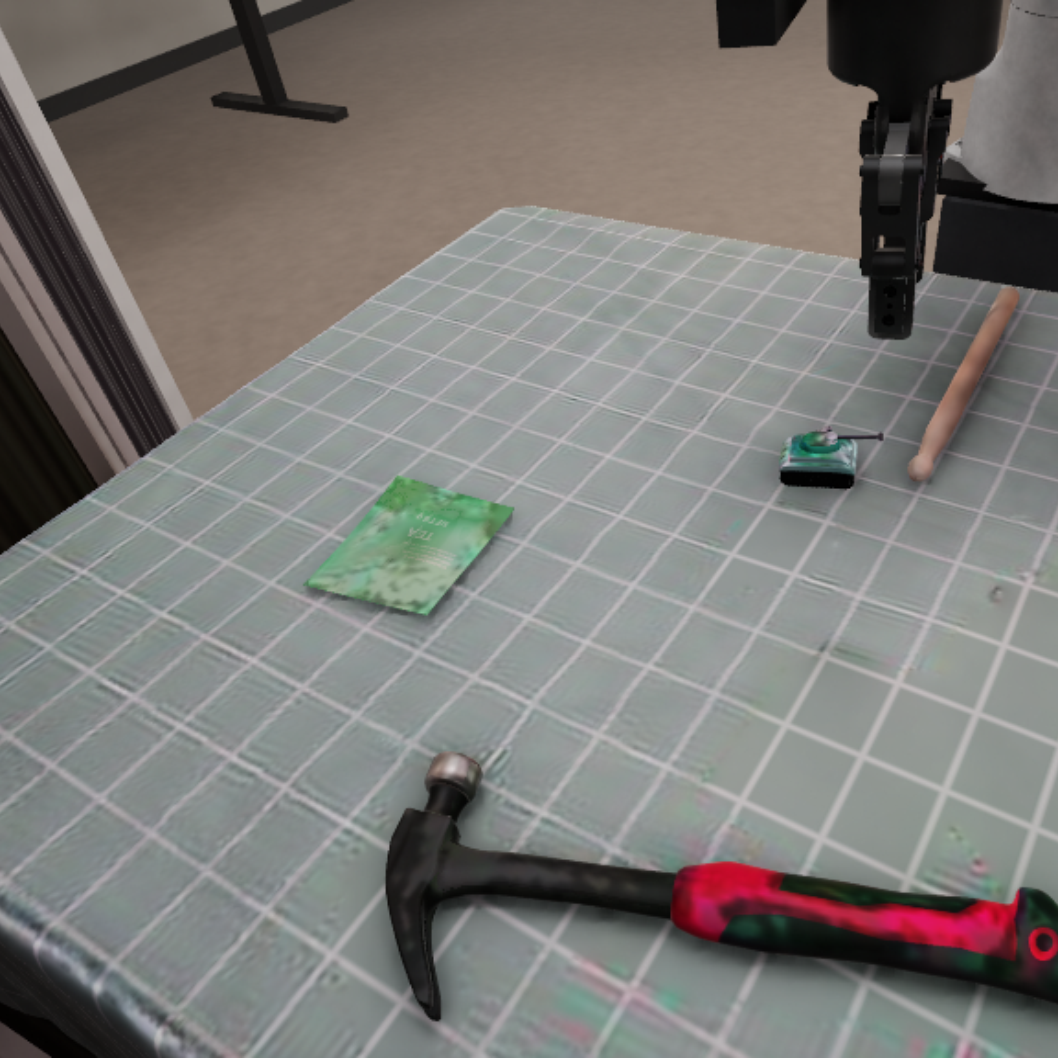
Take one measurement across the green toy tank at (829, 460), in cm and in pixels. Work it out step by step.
Actual span ≈ 3.4 cm
Opposite edges: (828, 488), (832, 431)
Span in the image = √((832 − 828)² + (488 − 431)²) = 57 px
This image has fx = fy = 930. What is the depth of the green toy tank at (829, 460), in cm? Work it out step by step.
Depth = focal length × actual span ÷ span in the image = 930 × 3.4 ÷ 57 = 55.5 cm
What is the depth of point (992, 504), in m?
0.543
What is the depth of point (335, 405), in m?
0.679
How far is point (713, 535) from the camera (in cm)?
54.6
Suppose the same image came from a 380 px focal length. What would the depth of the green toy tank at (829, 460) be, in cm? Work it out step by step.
Depth = focal length × actual span ÷ span in the image = 380 × 3.4 ÷ 57 = 22.7 cm
